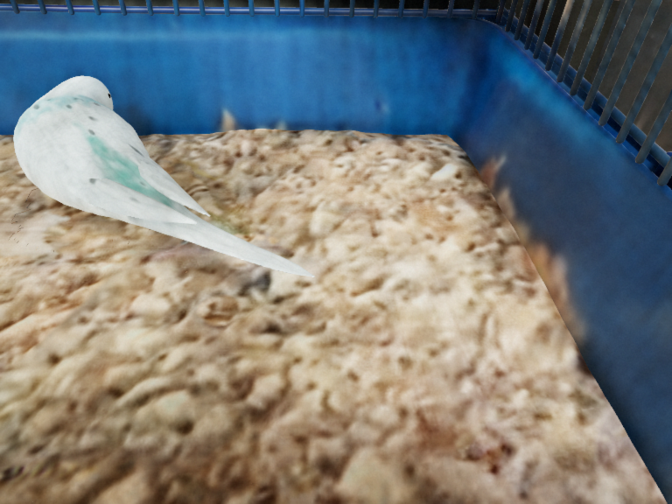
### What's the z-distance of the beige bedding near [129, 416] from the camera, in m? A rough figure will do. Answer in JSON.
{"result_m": 0.17}

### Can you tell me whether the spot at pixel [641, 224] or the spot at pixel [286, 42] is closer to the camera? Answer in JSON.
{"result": "spot at pixel [641, 224]"}

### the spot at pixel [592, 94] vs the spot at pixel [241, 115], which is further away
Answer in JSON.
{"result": "spot at pixel [241, 115]"}

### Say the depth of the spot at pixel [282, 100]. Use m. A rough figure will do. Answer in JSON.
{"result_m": 0.32}

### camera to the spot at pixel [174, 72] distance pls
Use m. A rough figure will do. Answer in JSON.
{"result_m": 0.31}

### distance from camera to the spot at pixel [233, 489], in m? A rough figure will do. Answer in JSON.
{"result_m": 0.16}

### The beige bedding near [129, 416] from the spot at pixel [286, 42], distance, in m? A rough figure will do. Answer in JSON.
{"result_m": 0.23}

